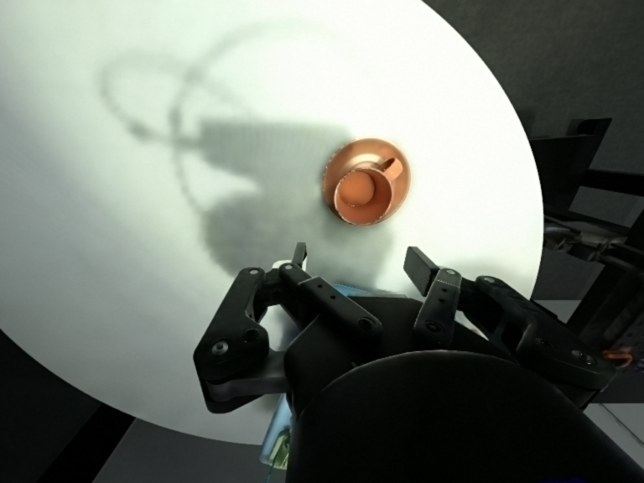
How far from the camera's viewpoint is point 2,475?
0.602 meters

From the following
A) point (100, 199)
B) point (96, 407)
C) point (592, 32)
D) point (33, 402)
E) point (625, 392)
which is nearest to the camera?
point (100, 199)

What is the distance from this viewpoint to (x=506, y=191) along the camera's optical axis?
9.78 inches

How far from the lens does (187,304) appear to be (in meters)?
0.332

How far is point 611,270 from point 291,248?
1.667 ft

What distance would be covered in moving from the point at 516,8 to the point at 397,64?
1432 mm

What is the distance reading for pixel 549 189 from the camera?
1.101 m

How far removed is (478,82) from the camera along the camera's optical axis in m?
0.201

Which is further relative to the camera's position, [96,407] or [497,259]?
[96,407]

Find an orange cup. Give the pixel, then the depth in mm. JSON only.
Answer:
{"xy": [374, 199], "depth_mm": 237}

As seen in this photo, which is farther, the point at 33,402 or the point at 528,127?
the point at 528,127

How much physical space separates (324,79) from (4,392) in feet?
3.857

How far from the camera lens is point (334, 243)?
0.281 metres

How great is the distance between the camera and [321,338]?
0.246ft

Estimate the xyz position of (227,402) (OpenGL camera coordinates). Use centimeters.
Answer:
(-3.3, -5.5, -7.0)

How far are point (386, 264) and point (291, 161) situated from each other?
7.54 inches

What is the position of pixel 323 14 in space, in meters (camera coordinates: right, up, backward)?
(0.001, 0.201, -0.180)

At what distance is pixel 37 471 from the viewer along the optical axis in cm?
68.4
